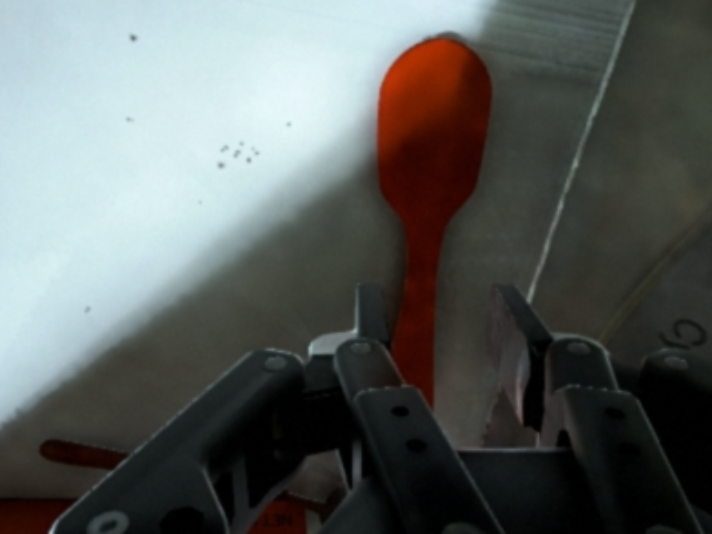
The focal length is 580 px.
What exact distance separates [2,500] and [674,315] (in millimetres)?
257

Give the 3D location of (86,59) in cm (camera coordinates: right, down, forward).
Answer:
(-7.7, -5.8, 16.6)

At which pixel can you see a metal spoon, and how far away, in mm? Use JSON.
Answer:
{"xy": [89, 456], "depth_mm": 222}

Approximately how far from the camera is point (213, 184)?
18.6cm

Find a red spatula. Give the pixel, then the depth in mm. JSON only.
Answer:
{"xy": [440, 79], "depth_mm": 179}

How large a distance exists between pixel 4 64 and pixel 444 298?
15.8 cm

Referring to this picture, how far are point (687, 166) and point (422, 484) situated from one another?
0.458 ft

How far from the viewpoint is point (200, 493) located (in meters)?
0.084

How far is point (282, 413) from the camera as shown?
0.116 meters

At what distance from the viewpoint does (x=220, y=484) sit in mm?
103

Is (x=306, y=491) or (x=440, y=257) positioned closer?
(x=440, y=257)

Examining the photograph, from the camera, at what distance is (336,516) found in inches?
3.39

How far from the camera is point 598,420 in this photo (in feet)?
0.315

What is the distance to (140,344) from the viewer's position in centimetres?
20.7

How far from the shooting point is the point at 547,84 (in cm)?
18.9

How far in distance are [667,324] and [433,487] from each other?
13.3 centimetres

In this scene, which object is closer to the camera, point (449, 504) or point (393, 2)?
point (449, 504)

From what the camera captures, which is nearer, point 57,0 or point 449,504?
point 449,504

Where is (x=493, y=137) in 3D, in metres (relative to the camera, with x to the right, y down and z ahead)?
(0.044, -0.042, 0.193)
